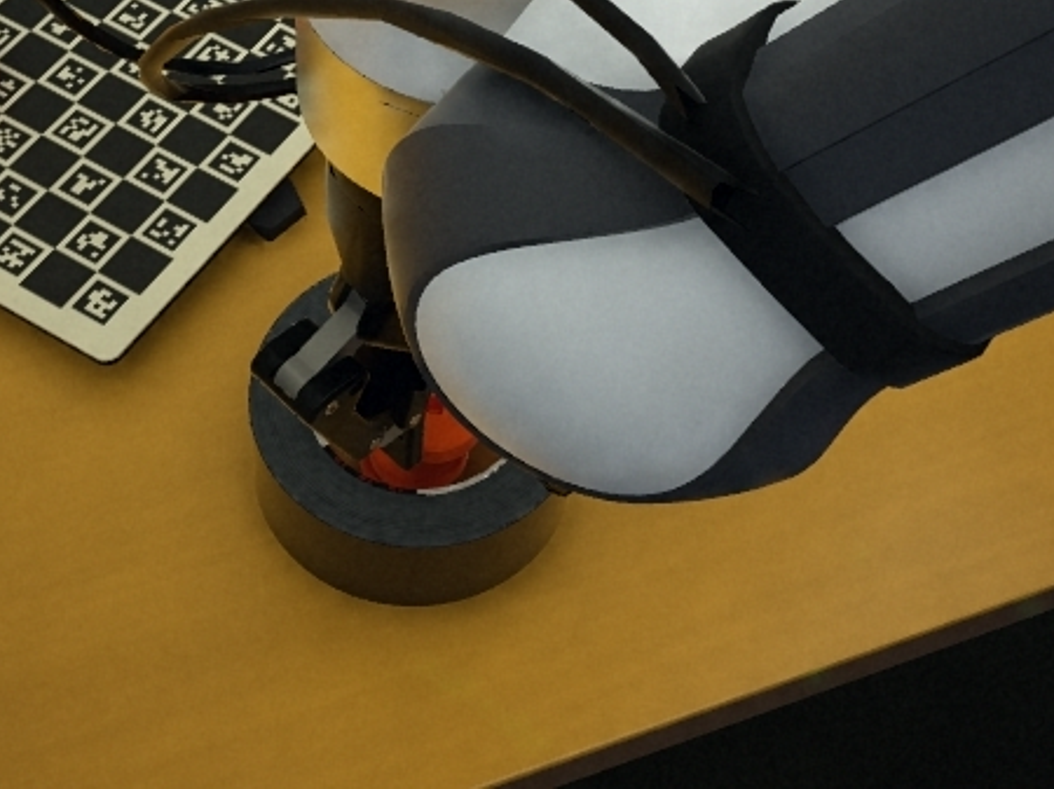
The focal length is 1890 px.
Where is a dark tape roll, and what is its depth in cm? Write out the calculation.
Pixel: (450, 530)
Opposite edges: (253, 469), (531, 560)
Apparent size = √((531 − 253)² + (560 − 469)²) = 293 px
Real size ≈ 10.2 cm
Depth = focal length × real size / apparent size = 1890 × 10.2 / 293 = 65.8 cm
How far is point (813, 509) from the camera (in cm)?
70.7
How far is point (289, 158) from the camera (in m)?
0.743
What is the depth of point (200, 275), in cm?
72.8
